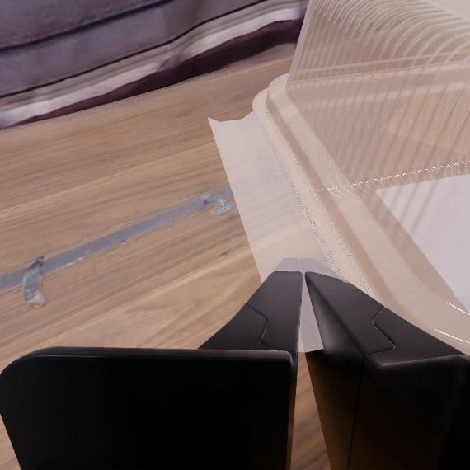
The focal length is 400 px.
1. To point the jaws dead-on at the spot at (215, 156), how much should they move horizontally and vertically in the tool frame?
2.3 in left, 1.8 in down
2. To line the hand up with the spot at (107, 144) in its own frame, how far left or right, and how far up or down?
7.4 in left, 1.5 in down
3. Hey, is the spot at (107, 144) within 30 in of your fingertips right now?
yes
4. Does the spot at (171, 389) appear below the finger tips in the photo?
yes
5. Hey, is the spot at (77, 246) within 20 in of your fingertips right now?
yes
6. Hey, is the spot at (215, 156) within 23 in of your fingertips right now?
yes
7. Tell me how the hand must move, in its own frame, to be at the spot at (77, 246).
6.5 in left, 3.7 in down, 8.2 in forward
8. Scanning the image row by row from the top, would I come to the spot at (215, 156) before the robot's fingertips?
yes
